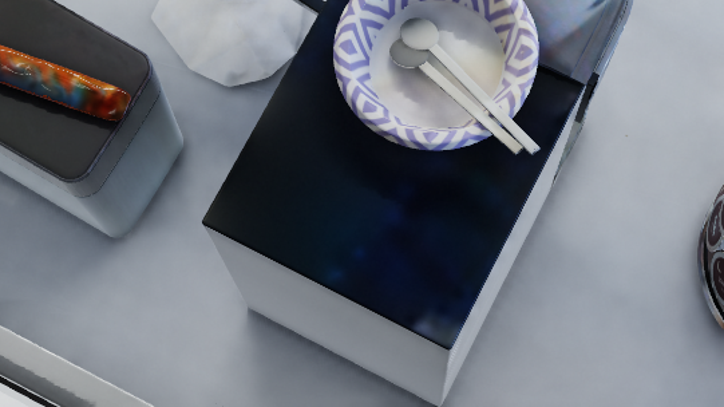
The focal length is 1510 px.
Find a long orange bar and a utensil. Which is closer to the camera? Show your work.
Long orange bar: at (105, 107), depth ~ 123.1 cm
Utensil: at (416, 56), depth ~ 109.4 cm
Comparison: 109.4 < 123.1
Closer: utensil
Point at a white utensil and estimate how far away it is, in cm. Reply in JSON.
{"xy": [416, 31], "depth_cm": 110.4}
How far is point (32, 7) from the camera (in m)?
1.27
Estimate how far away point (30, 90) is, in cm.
123.8
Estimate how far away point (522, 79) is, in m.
1.06
